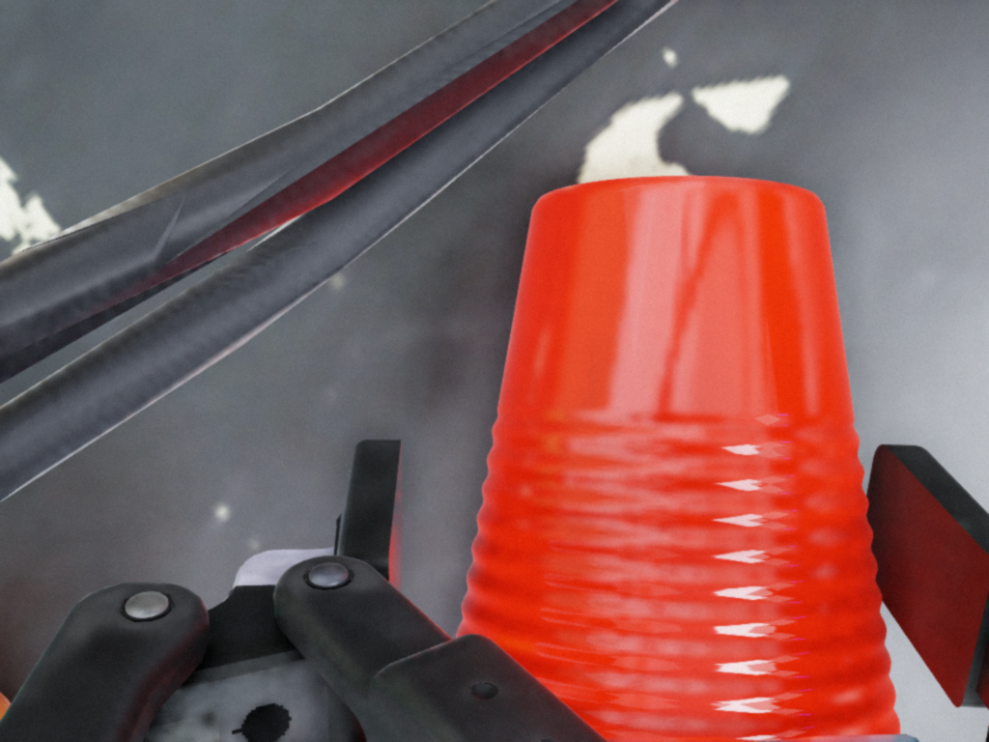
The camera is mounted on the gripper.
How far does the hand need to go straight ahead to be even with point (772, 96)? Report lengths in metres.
Point (772, 96) is 0.027 metres ahead.
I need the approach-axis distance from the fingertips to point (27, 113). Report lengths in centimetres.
2.6 centimetres along the approach axis.
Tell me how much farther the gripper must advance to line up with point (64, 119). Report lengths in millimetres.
It's 26 millimetres.
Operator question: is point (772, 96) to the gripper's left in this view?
no
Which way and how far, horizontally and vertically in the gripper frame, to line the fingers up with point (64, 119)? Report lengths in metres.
Shift 0.092 metres left and 0.055 metres up.
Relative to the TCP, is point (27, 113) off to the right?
no
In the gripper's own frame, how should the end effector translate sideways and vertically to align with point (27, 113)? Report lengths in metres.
Go 0.098 metres left and 0.056 metres up.
